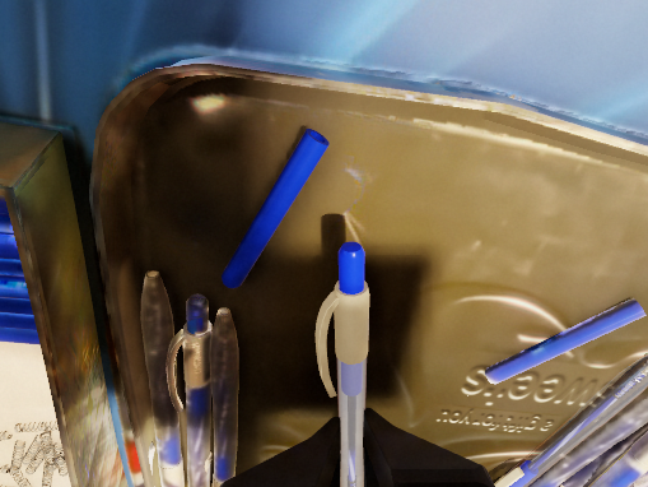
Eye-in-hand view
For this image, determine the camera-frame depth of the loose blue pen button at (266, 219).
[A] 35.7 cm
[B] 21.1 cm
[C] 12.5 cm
C
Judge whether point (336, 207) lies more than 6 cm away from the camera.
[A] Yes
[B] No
A
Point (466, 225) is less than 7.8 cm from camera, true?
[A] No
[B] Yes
A
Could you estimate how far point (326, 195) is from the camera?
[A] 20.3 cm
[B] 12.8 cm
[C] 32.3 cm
B
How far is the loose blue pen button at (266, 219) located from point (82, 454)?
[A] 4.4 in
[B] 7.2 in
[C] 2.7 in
A
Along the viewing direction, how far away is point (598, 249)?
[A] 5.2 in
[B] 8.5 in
A
